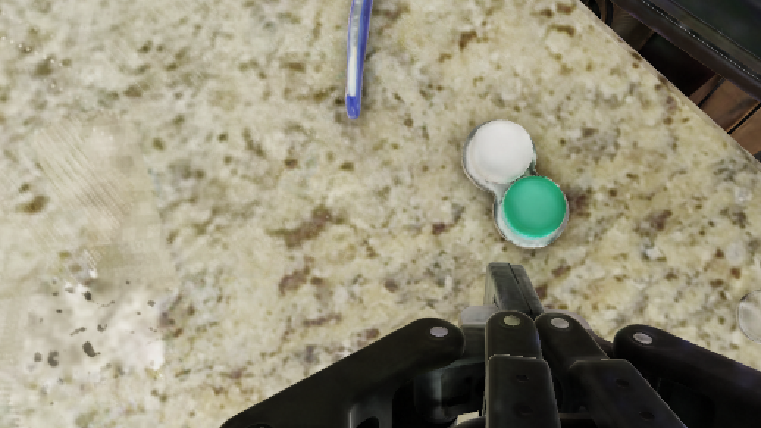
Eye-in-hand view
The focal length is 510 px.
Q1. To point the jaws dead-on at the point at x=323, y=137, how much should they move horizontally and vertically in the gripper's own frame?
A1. left by 7.7 cm and up by 3.2 cm

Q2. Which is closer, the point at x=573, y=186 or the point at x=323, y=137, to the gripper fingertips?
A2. the point at x=573, y=186

